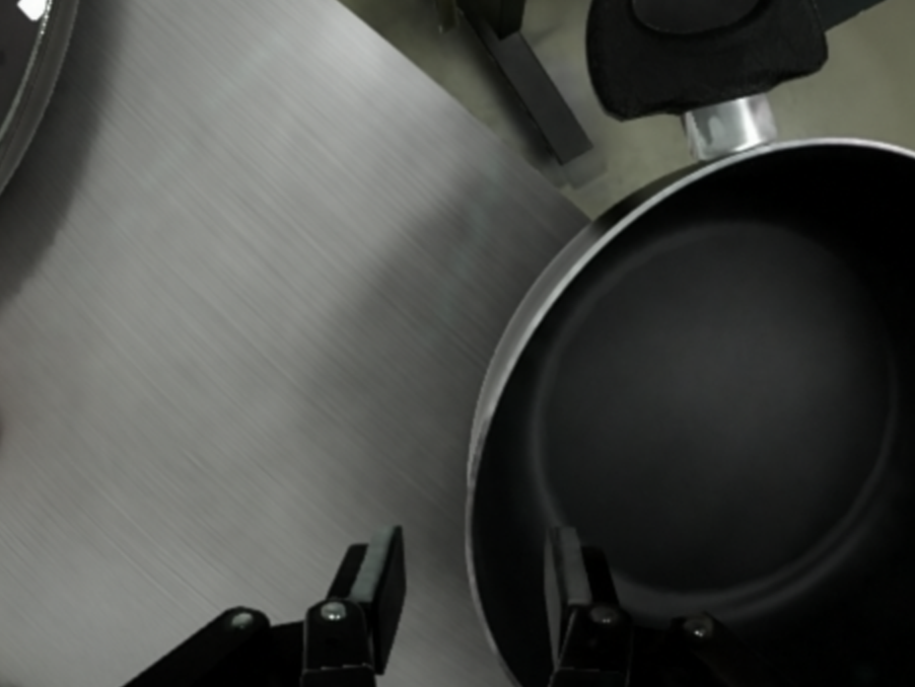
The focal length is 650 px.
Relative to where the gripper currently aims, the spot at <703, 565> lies 0.111m right and 0.085m down.
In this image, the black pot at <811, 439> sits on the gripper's right.
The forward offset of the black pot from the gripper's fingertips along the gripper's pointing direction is 0.127m.
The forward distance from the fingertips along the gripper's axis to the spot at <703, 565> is 0.126m.
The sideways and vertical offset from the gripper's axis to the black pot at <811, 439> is 0.162m right and 0.019m down.
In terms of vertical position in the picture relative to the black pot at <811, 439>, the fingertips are further down.
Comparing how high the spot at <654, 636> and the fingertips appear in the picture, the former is lower.
